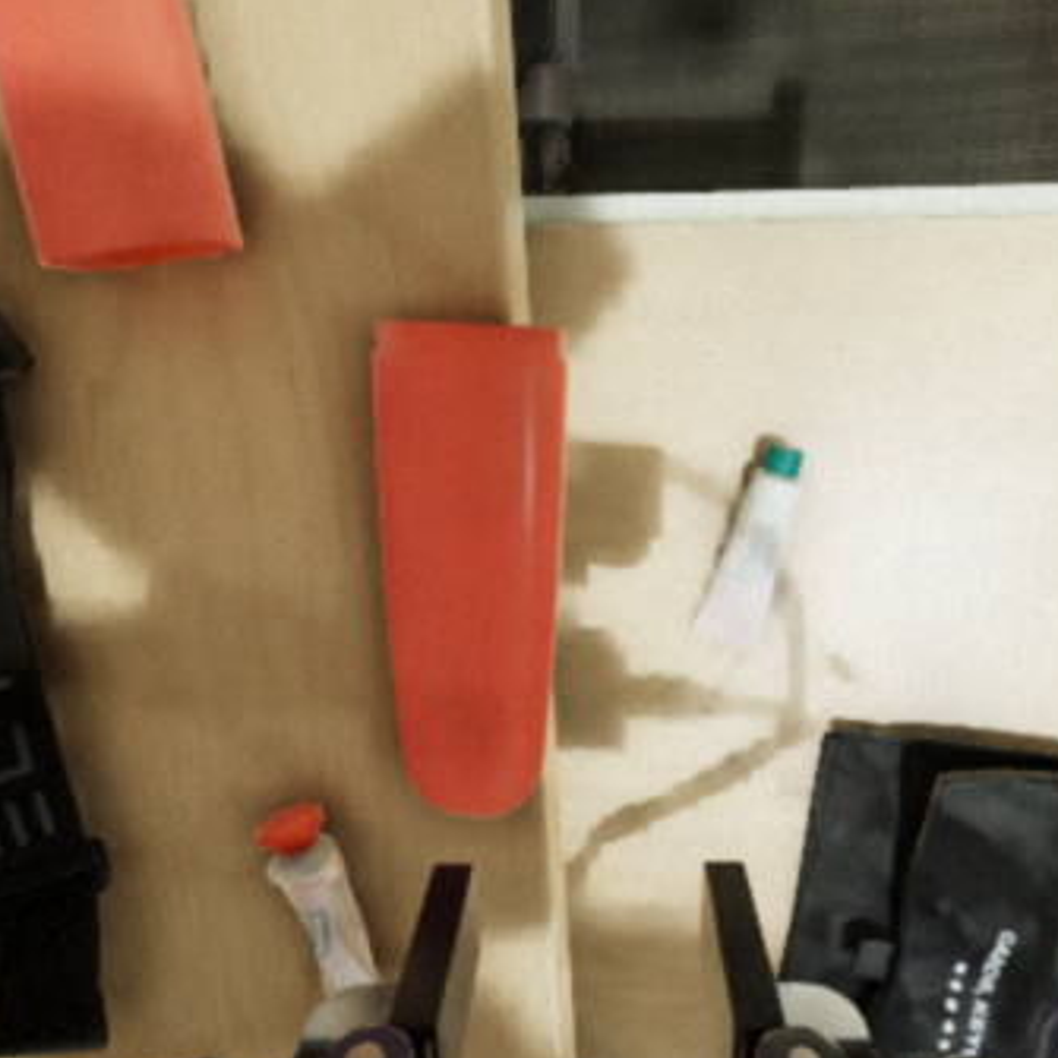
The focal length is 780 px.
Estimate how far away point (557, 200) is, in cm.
24.1
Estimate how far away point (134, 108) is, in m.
0.155
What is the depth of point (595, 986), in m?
0.321
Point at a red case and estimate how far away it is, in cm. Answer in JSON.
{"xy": [472, 525], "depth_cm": 17.4}
